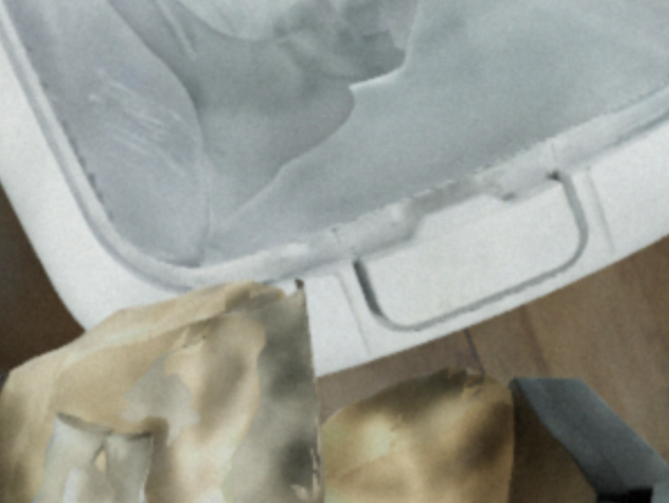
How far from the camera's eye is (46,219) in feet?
1.566

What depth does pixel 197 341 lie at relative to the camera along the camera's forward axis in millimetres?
108

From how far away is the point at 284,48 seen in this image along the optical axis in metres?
0.664

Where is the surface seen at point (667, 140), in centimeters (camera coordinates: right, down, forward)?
(12.6, -4.2, 48.7)

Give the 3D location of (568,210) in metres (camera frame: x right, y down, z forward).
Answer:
(0.089, -0.015, 0.489)

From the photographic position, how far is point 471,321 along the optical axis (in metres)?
0.503

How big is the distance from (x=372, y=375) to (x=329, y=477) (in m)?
0.956

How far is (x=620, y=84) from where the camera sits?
0.537 metres

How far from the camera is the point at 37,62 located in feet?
1.655

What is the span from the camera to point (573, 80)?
0.549 meters

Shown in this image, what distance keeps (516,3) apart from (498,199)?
148 mm

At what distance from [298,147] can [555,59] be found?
11.9 cm

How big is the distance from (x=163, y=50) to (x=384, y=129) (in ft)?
0.365

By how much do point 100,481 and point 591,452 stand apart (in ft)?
0.136

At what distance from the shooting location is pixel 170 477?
0.110 metres

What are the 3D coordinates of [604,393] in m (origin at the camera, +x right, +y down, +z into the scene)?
(0.228, 0.120, 1.091)

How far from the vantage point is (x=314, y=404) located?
0.366 ft

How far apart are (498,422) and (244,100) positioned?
495 mm
